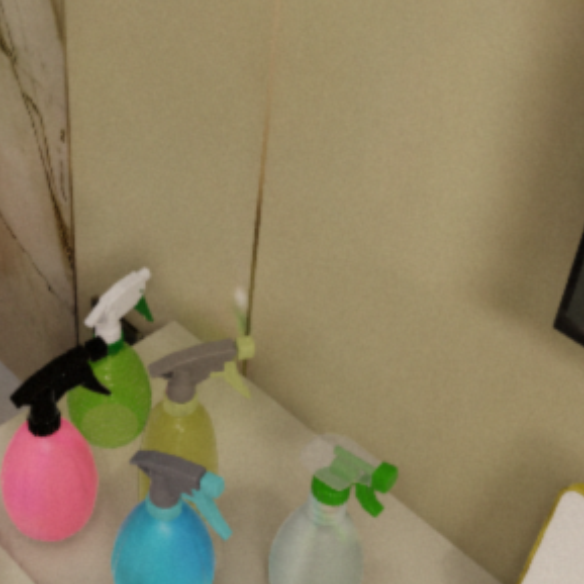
**Question:** What would you say the width of the pink spray bottle at pixel (43, 504) is, in centimetres?
**Answer:** 8.9

